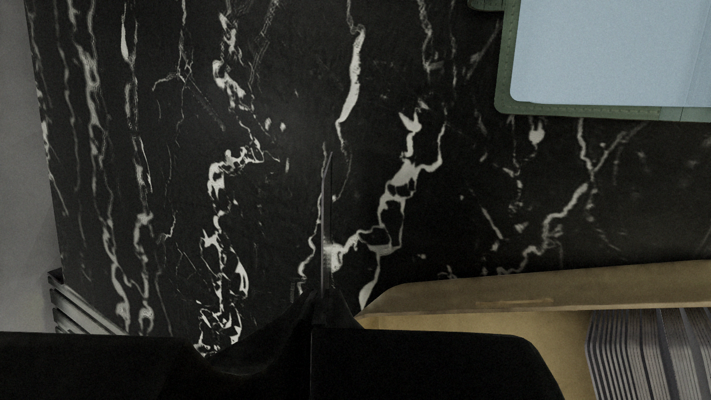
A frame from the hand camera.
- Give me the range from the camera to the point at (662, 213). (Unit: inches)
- approximately 5.9 inches
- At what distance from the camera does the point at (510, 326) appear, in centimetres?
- approximately 18.9 centimetres
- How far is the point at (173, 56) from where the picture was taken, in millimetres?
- approximately 266 millimetres
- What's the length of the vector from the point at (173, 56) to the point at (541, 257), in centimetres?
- approximately 26.2 centimetres
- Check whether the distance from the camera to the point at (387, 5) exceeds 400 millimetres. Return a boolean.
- false
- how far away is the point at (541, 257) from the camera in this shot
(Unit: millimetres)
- approximately 176 millimetres
